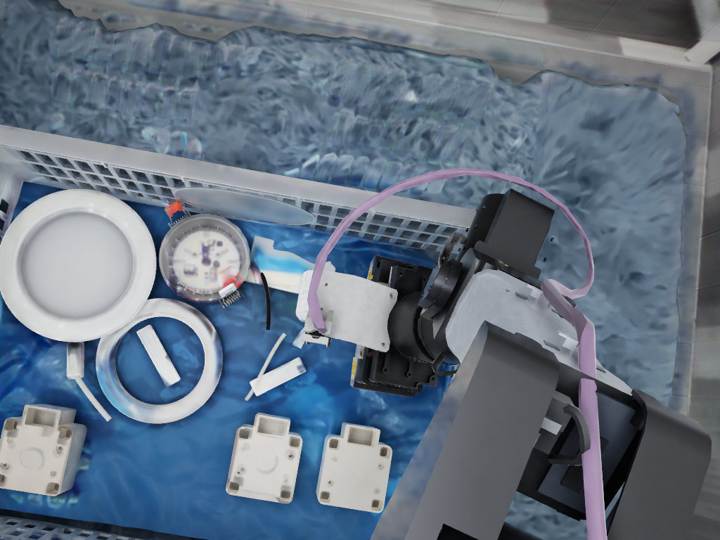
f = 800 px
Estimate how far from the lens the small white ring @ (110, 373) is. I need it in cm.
77.0 cm.
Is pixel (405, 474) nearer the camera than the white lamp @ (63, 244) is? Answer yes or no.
Yes.
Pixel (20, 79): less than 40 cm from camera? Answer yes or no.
No.
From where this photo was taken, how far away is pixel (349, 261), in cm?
81.3 cm.
